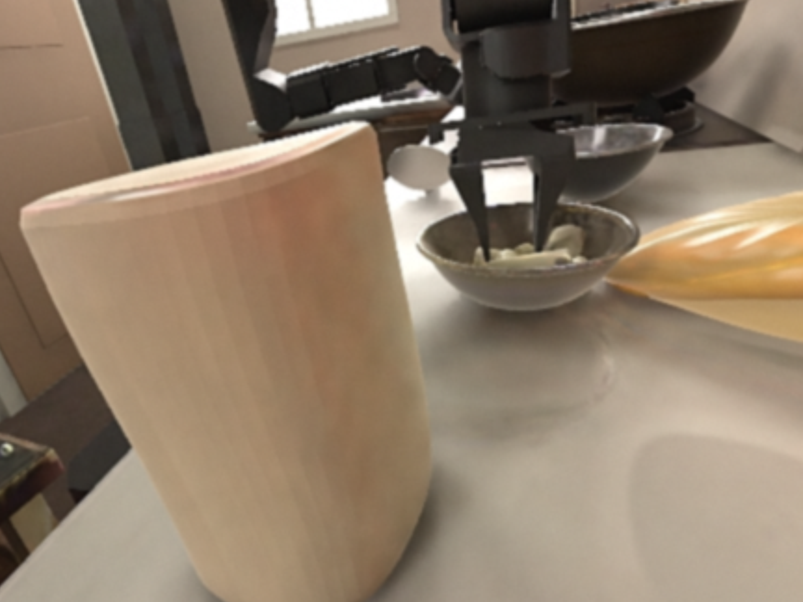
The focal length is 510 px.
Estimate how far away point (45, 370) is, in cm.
184.9
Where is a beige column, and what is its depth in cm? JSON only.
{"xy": [259, 394], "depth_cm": 13.2}
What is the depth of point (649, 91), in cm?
70.4
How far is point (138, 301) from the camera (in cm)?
11.7
